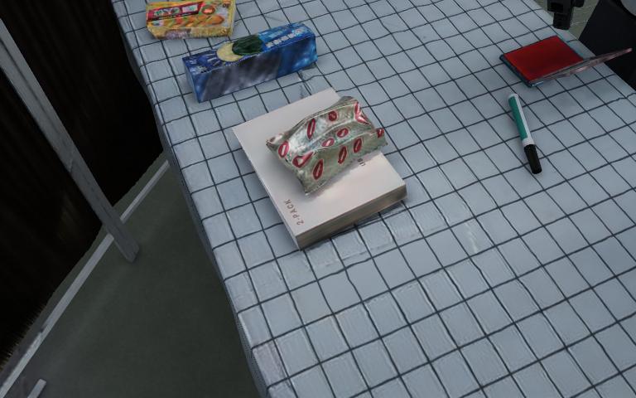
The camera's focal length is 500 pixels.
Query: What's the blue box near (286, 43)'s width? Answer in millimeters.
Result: Roughly 77 mm.
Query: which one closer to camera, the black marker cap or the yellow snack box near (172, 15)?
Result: I'd say the black marker cap.
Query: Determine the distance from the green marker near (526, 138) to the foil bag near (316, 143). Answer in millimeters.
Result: 316 mm or so.
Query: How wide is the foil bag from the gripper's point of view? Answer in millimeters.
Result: 86 mm
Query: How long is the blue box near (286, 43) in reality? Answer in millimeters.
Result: Maybe 214 mm.
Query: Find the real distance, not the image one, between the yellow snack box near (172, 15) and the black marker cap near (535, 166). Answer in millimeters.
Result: Looks like 656 mm.
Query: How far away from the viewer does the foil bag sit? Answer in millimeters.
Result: Looks like 659 mm.
